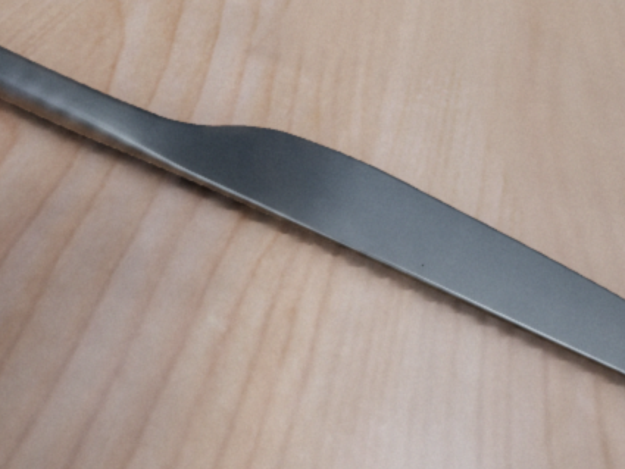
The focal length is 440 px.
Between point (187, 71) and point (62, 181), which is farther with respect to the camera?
point (187, 71)

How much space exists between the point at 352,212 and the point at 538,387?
0.124 ft

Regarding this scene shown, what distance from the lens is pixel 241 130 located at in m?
0.089

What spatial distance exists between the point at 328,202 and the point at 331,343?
0.025 m

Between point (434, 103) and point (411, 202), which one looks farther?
point (434, 103)

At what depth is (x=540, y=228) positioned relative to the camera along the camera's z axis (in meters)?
0.083

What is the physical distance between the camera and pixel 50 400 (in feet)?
0.186

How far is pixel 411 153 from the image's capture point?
9.2 cm

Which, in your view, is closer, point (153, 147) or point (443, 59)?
point (153, 147)

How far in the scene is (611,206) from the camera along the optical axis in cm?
8.7

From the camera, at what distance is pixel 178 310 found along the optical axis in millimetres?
67

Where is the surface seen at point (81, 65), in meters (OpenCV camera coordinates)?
(-0.056, -0.041, 0.103)

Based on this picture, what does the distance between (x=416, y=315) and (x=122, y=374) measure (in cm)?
4.5

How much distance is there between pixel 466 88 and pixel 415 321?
6.1cm

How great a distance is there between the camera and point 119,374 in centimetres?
6.0

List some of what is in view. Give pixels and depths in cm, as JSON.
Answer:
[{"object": "silver utensil", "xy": [225, 153], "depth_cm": 8.4}]

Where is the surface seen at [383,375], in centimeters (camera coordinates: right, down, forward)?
(1.0, 2.0, 6.4)

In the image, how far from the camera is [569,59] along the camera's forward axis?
0.377 ft
